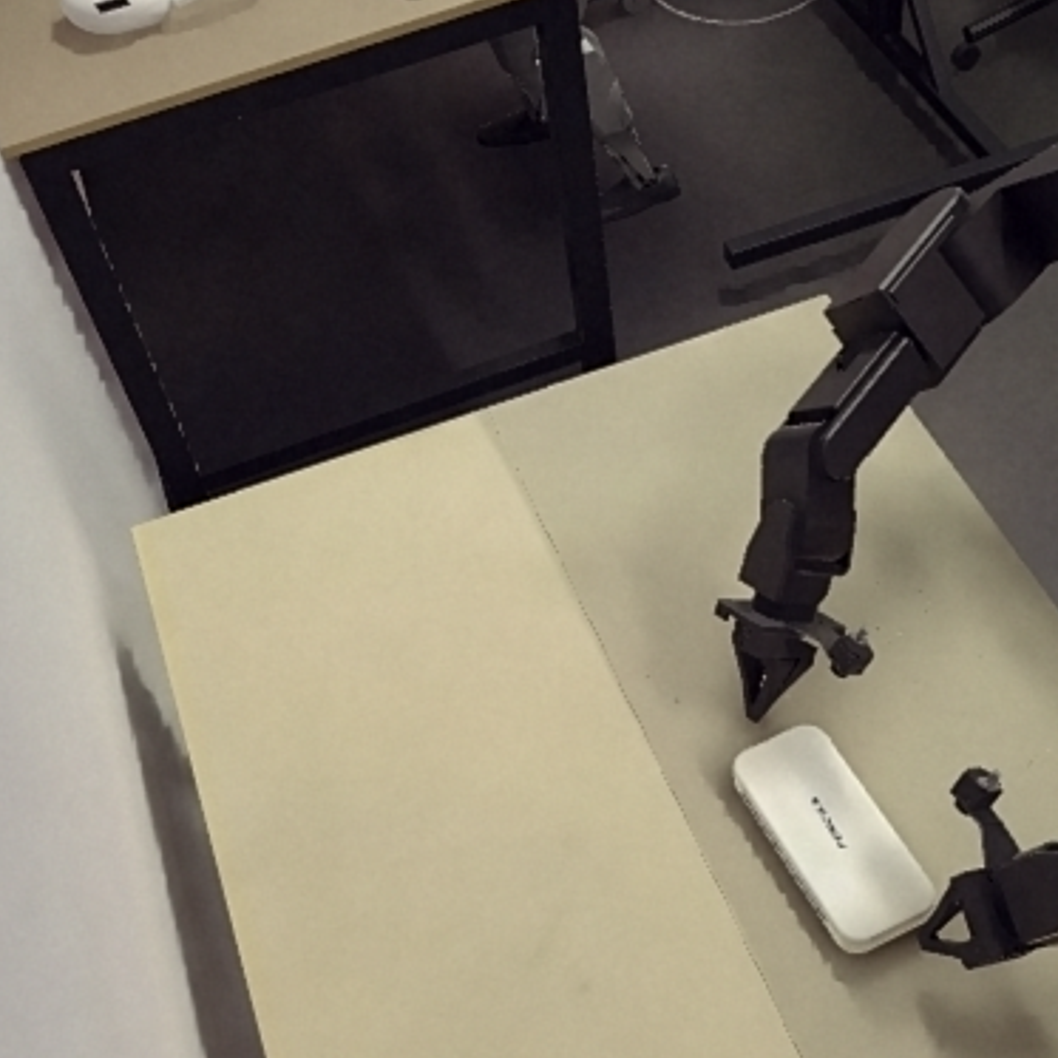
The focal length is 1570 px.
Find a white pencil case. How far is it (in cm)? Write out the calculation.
Location: (846, 897)
Opposite edges: (769, 740), (899, 934)
Span in the image = sqrt((899 - 769)**2 + (934 - 740)**2) = 234 px
Actual span ~ 20.2 cm
Depth = focal length * actual span / span in the image = 1570 * 20.2 / 234 = 135.5 cm
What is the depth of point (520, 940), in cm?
129.2
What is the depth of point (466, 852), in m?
1.347
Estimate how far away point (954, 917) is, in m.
1.263
